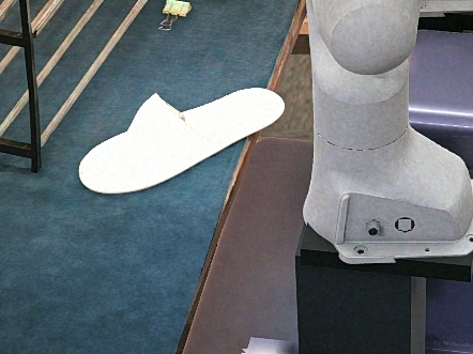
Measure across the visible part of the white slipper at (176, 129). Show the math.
Physical size ≈ 10.5 cm
Endpoints: (157, 94), (195, 164)
Apparent size = sqrt((195 - 157)^2 + (164 - 94)^2) = 80 px
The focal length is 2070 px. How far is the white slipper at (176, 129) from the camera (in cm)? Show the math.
Distance = focal length * physical size / apparent size = 2070 * 10.5 / 80 = 271.7 cm
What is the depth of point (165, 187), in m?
2.561
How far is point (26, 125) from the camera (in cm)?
266.0
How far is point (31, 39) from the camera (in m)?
2.465
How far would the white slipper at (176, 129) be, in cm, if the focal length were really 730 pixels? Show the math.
Distance = focal length * physical size / apparent size = 730 * 10.5 / 80 = 95.8 cm
